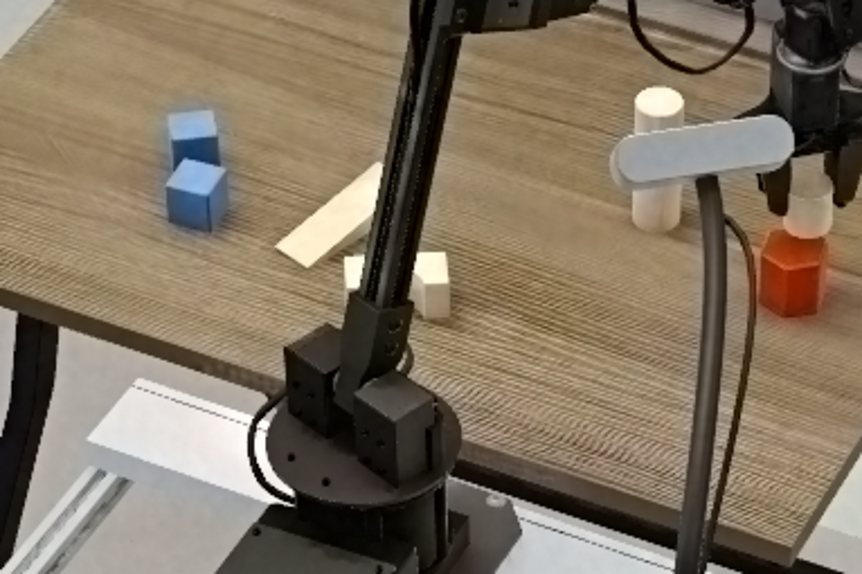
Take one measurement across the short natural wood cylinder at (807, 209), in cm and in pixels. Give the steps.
Real size ≈ 4.1 cm
Edges: (807, 169), (807, 238)
Apparent size = 238 − 169 = 69 px
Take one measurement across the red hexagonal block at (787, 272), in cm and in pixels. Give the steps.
Real size ≈ 4.0 cm
Edges: (758, 270), (825, 276)
Apparent size = √((825 − 758)² + (276 − 270)²) = 67 px
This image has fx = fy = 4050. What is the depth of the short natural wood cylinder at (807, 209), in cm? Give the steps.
Distance from the camera = focal length × real size ÷ apparent size = 4050 × 4.1 ÷ 69 = 240.7 cm
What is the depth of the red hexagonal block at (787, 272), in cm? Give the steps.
Distance from the camera = focal length × real size ÷ apparent size = 4050 × 4.0 ÷ 67 = 241.8 cm
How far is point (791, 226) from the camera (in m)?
2.403
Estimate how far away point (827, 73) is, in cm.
233.3
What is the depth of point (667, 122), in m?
2.435
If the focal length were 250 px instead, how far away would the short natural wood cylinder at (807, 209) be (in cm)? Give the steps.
Distance from the camera = focal length × real size ÷ apparent size = 250 × 4.1 ÷ 69 = 14.9 cm
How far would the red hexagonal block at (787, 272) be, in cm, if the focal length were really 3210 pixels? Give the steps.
Distance from the camera = focal length × real size ÷ apparent size = 3210 × 4.0 ÷ 67 = 191.6 cm
